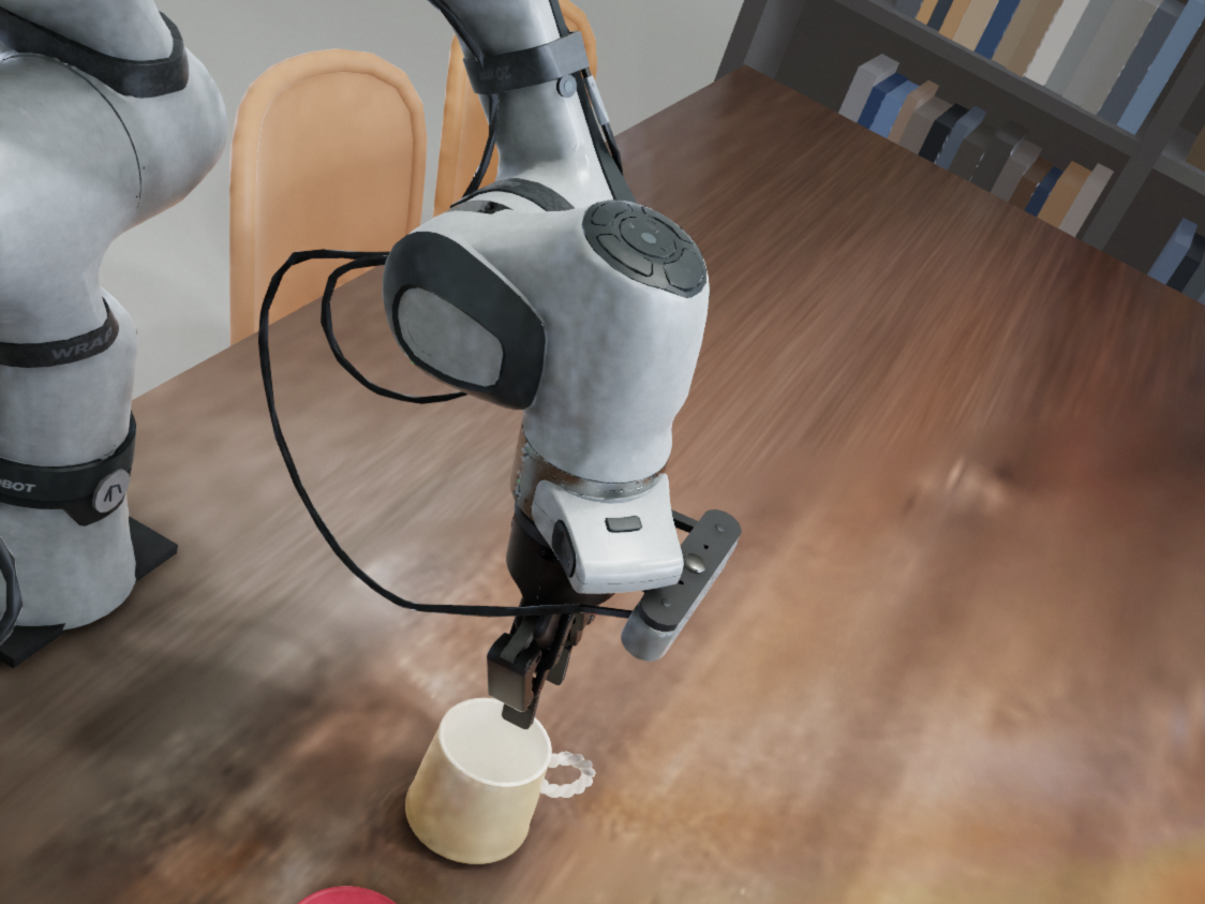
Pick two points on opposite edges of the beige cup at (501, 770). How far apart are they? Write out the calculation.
Actual span ≈ 11.4 cm
Endpoints: (438, 853), (539, 722)
Span in the image = √((539 − 438)² + (853 − 722)²) = 165 px
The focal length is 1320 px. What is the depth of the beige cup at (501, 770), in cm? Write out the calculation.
Distance from the camera = focal length × actual span ÷ span in the image = 1320 × 11.4 ÷ 165 = 91.2 cm
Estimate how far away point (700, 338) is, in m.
0.706
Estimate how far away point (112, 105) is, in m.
0.755
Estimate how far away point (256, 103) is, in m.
1.590
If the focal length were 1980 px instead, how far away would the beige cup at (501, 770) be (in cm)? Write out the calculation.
Distance from the camera = focal length × actual span ÷ span in the image = 1980 × 11.4 ÷ 165 = 136.8 cm
